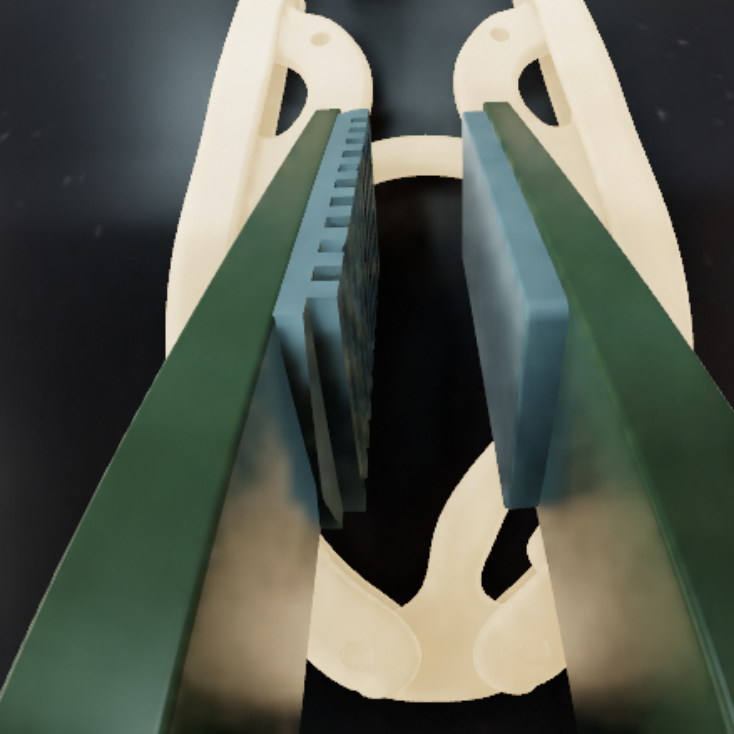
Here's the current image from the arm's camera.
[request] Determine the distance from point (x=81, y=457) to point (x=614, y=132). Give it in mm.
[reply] Roughly 95 millimeters.
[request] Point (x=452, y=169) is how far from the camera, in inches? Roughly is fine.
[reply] 3 inches, roughly.
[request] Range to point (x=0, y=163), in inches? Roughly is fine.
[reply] About 4 inches from the camera.
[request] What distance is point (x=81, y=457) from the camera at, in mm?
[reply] It's 85 millimeters away.
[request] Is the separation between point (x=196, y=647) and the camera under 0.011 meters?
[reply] No
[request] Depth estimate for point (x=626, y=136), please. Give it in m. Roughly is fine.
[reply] 0.08 meters or so.
